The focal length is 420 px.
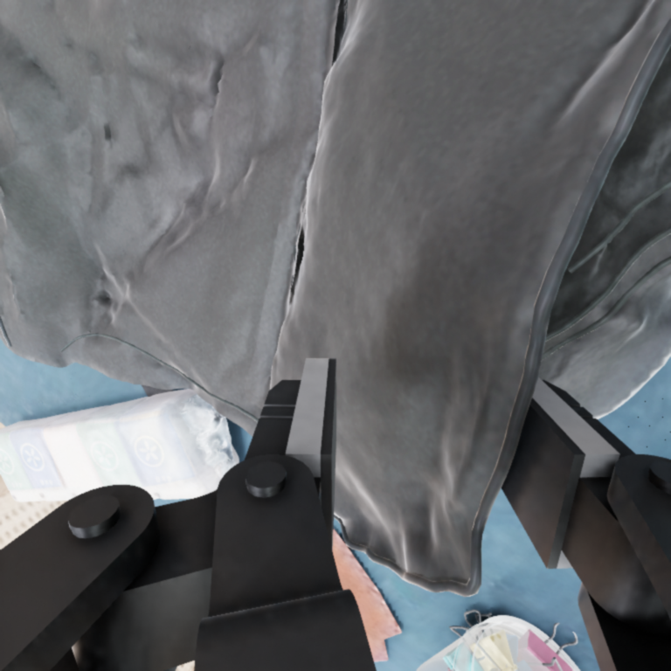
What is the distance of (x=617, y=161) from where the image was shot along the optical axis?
0.159m

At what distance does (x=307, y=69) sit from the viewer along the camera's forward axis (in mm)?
179

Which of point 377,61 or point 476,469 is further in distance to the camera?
point 377,61

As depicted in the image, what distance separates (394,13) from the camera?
127mm

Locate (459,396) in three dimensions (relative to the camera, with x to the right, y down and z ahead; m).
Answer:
(0.027, 0.013, 0.091)

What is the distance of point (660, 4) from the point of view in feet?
0.203

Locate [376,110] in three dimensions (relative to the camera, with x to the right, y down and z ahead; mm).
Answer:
(12, -65, 122)

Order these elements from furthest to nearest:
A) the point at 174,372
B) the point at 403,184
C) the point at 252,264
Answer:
the point at 174,372 > the point at 252,264 > the point at 403,184

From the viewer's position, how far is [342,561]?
318 mm

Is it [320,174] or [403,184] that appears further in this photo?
[320,174]

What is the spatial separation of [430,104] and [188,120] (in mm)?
172

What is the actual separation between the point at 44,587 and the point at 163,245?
10.12 inches

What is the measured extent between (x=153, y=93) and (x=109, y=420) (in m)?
0.235

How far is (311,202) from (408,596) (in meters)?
0.288

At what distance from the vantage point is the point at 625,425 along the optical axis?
0.214 m

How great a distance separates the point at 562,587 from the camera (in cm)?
25.4

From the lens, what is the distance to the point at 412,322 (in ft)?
0.328
